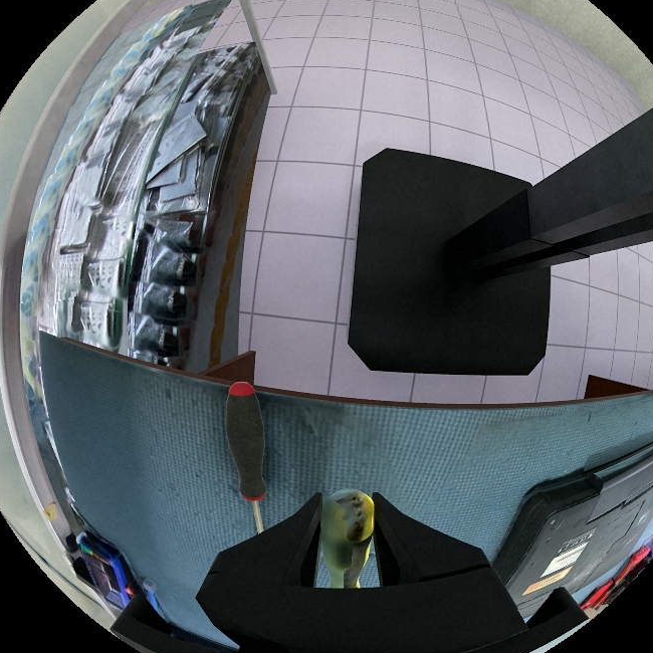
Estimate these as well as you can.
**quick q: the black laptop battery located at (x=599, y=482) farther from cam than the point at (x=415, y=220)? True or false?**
false

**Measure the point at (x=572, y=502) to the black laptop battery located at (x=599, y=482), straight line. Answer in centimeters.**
approx 4.1 centimeters

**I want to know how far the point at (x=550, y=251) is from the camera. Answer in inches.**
The depth is 13.4 inches.

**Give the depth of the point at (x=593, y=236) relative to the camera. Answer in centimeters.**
The depth is 23.6 centimeters.

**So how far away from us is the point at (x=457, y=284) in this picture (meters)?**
I'd estimate 0.638 meters.

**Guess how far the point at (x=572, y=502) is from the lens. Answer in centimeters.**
Roughly 12.9 centimeters.

